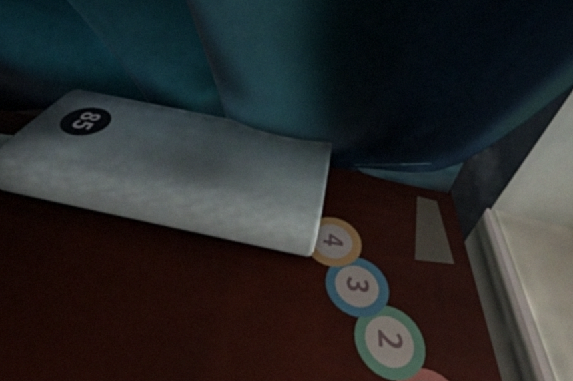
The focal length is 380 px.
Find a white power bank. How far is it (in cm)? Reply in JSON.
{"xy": [108, 154], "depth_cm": 17.5}
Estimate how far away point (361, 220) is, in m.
0.194
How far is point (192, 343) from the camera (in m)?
0.139
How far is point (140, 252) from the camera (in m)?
0.165
